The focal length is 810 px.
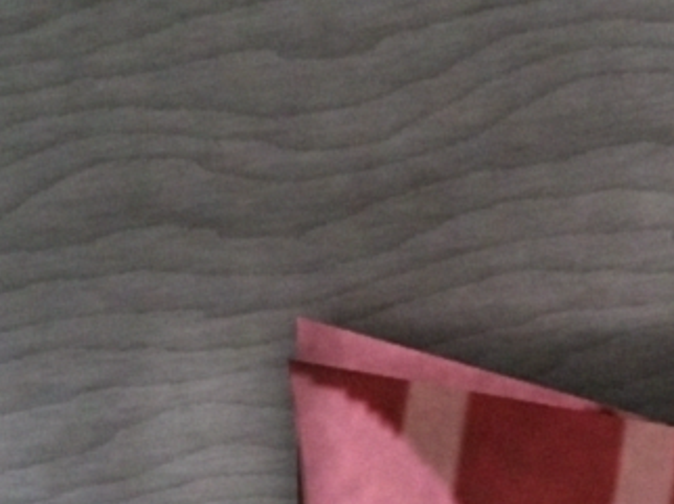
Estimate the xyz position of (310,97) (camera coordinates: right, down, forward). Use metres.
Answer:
(-0.003, -0.020, 0.106)

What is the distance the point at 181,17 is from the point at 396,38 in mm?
28

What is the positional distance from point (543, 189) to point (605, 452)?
0.114ft

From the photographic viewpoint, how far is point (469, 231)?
0.356ft

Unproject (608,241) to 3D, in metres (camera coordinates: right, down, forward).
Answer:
(0.037, -0.001, 0.108)

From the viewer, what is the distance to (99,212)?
10.9cm

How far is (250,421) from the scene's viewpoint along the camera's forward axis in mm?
114

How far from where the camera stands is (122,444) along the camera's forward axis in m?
0.115

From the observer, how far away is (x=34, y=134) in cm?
10.7

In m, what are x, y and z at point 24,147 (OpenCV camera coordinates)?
(-0.041, -0.014, 0.108)

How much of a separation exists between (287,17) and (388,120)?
18 millimetres

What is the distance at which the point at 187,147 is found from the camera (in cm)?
10.7

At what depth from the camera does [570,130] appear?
0.106 m

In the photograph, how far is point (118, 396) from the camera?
0.114 m

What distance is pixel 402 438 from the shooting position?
0.101 metres

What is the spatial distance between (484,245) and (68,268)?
2.22 inches
